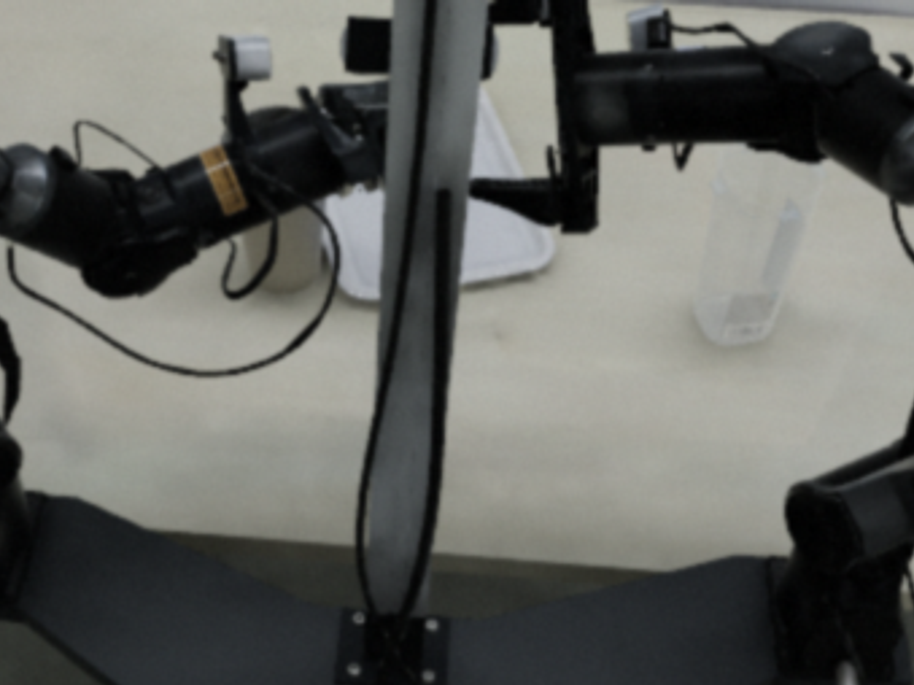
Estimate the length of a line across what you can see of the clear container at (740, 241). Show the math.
Actual span ≈ 7.3 cm
Edge pixels: (706, 232), (795, 263)
Span in pixels = sqrt((795 - 706)^2 + (263 - 232)^2) = 94 px
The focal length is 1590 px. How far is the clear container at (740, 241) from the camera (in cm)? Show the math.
Distance = focal length * actual span / span in pixels = 1590 * 7.3 / 94 = 123.5 cm
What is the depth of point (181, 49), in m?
1.56
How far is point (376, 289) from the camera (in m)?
1.35
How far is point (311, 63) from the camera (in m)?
1.54
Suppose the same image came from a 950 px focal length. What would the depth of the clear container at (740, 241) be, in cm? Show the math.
Distance = focal length * actual span / span in pixels = 950 * 7.3 / 94 = 73.8 cm
